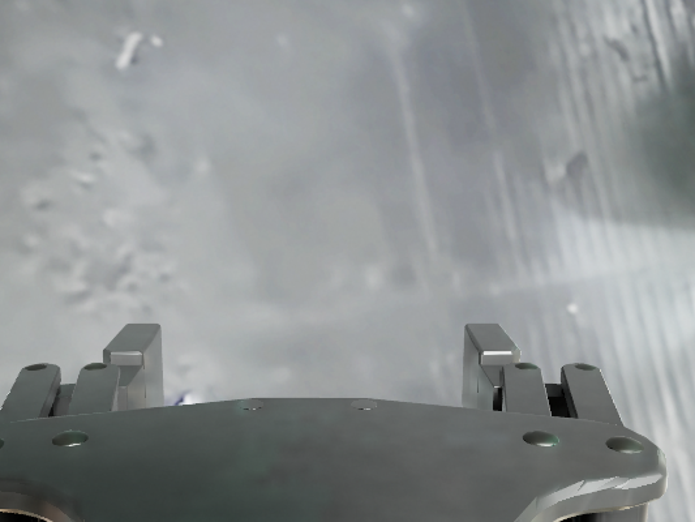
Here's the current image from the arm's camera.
How far away from the viewer does point (503, 371) sit? approx. 0.15 m
How much is the distance from point (503, 371) to point (378, 480)? approx. 0.06 m
Need depth of point (65, 402) from the camera. approx. 0.15 m
What's the camera depth reading for point (41, 367)? approx. 0.15 m
Give the depth of point (63, 496) relative to the camera. approx. 0.09 m
